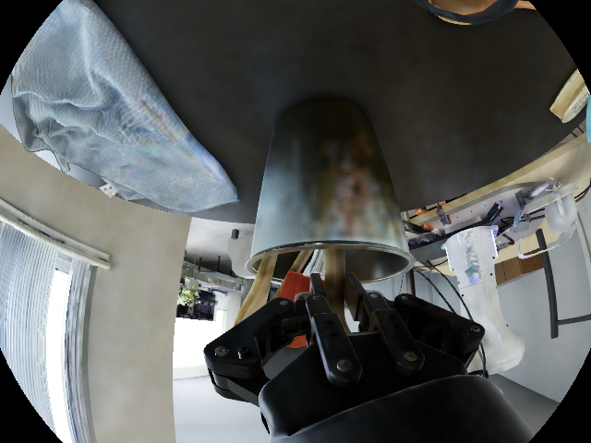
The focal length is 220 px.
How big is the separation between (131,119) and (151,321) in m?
0.796

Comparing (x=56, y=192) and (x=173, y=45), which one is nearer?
(x=173, y=45)

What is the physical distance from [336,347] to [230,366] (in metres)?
0.041

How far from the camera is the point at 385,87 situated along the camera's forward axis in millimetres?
180

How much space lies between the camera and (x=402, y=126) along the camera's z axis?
0.224m

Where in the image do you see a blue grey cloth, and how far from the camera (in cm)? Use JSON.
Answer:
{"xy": [117, 101], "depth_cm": 16.2}

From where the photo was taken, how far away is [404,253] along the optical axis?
0.132 metres

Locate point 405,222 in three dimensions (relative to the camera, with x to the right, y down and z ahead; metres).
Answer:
(0.255, 0.003, 0.469)

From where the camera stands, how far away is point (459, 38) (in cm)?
11.0

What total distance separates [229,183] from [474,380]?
342mm

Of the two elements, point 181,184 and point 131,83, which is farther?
point 181,184

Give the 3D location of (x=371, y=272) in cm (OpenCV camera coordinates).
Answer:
(8.3, 5.6, 22.8)

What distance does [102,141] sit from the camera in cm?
21.4

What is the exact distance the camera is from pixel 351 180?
0.483ft

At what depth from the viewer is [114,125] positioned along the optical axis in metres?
0.188

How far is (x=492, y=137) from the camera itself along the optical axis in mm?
204

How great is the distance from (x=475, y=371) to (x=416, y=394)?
54.3 cm
